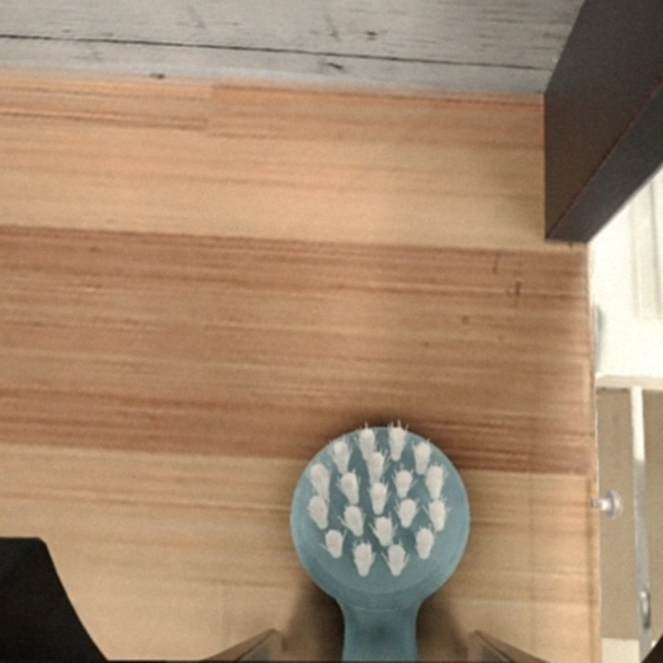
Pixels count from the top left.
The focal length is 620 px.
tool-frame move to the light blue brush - right 0.4 centimeters; up 3.4 centimeters; forward 1.6 centimeters
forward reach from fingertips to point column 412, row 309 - 5.3 centimeters
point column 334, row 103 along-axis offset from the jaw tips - 9.0 centimeters
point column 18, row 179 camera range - 18.1 centimeters
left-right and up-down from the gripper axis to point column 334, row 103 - left 1.3 centimeters; up 11.7 centimeters
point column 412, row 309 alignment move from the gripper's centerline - right 1.0 centimeters; up 6.4 centimeters
